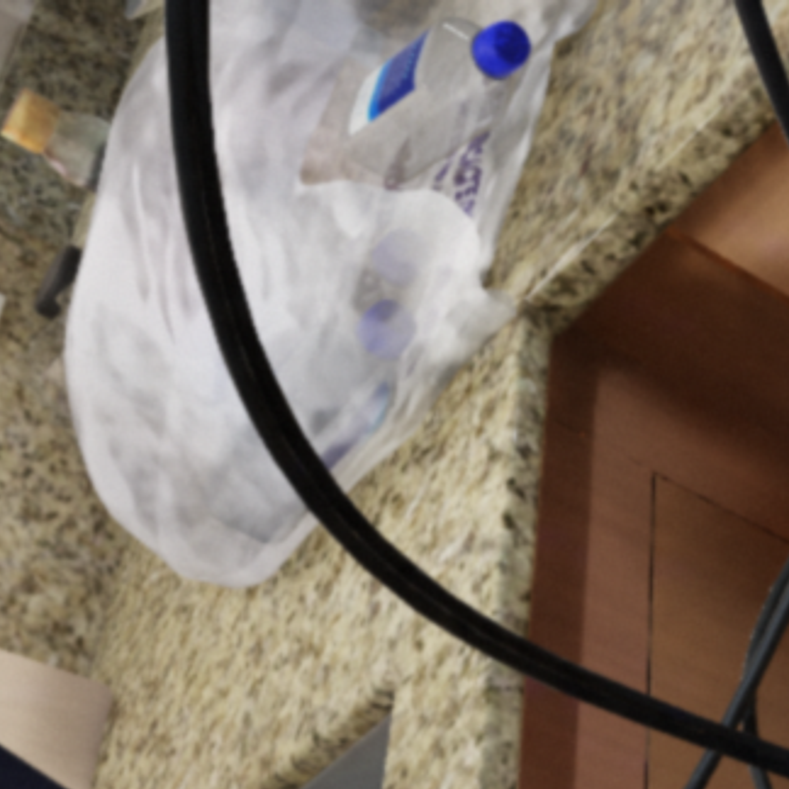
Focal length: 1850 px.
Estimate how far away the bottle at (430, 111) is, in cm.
117.9
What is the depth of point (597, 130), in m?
1.01
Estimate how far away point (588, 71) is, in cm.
106.7
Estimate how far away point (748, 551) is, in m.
1.05
